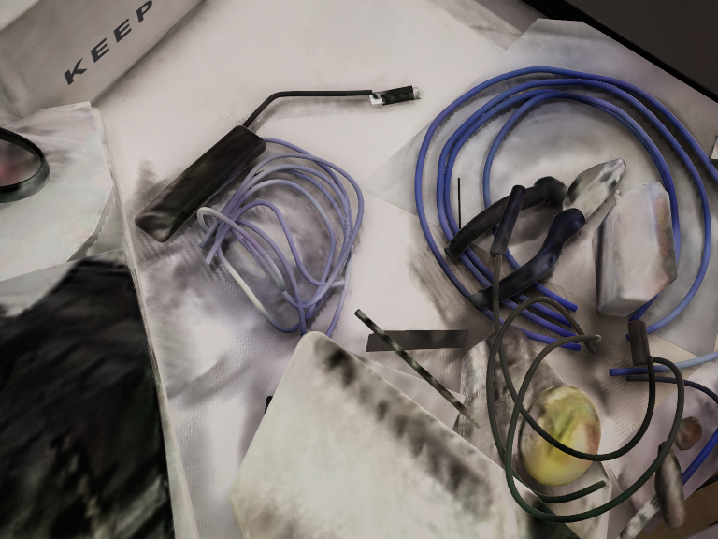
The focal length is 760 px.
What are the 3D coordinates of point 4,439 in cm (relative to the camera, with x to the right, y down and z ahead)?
(-18.0, 8.6, 38.3)

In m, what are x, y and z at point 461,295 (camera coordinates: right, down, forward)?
(0.070, 0.018, 0.515)

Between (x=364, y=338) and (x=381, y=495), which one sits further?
(x=364, y=338)

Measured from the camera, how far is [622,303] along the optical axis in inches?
19.40

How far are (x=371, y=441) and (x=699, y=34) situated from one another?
16.43 inches

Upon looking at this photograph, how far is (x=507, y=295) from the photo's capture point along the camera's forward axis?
19.70 inches

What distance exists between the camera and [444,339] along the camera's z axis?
47.3 centimetres

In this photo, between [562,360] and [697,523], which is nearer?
[562,360]

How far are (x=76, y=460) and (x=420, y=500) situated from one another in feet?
0.590

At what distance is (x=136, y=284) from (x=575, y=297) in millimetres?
292

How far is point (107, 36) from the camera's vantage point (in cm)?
49.9

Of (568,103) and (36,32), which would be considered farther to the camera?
(568,103)

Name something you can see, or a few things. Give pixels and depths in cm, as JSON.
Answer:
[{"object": "black adapter cable", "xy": [193, 180], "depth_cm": 50.4}, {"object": "blue cable coil", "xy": [653, 152], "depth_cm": 56.7}, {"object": "purple cable coil", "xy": [232, 215], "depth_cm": 50.4}, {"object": "pliers", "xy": [594, 191], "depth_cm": 54.8}]

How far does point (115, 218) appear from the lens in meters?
0.459

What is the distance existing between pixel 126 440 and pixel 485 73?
1.240 feet

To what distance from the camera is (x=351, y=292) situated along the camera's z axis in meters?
0.507

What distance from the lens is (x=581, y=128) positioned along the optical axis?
576mm

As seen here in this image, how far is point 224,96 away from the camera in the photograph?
0.550 meters
